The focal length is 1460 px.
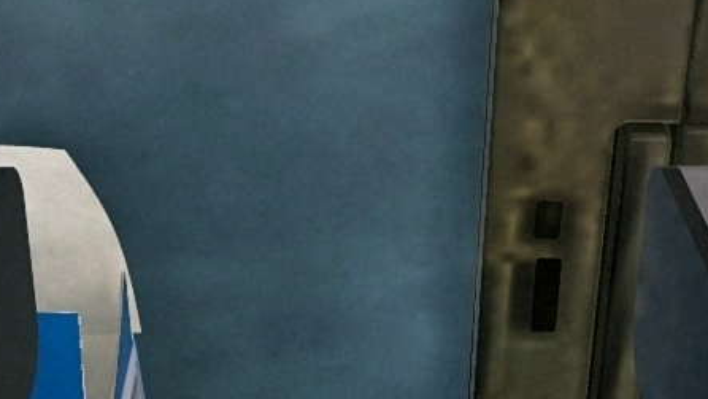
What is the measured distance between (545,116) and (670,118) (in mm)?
18

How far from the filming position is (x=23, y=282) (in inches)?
4.99

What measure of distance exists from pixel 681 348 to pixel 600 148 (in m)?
0.10

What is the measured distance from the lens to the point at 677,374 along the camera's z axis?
11.6cm

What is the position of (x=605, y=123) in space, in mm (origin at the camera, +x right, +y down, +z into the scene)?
(36, -11, 210)

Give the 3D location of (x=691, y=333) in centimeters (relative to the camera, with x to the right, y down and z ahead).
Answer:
(2.6, 1.0, 11.1)

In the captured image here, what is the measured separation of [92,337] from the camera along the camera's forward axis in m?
0.25

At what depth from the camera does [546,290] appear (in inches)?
8.80

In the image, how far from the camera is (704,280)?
10.7 cm

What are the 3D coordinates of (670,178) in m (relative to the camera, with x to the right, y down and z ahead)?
(0.026, -0.002, 0.119)

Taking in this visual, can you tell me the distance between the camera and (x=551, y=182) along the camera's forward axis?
21.5 centimetres

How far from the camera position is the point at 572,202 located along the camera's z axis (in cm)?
21.7

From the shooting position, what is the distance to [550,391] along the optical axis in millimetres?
232

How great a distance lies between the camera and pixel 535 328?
0.23 metres

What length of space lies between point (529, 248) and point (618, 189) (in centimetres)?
1.6

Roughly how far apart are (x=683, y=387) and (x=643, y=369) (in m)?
0.01

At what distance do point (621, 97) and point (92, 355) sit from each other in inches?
3.94
